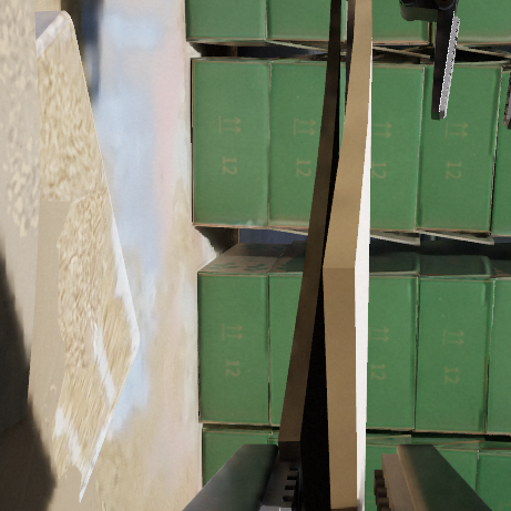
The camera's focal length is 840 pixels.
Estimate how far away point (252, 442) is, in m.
1.071
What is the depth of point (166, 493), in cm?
91.9
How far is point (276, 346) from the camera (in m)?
1.023
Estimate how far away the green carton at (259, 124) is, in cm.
95.7
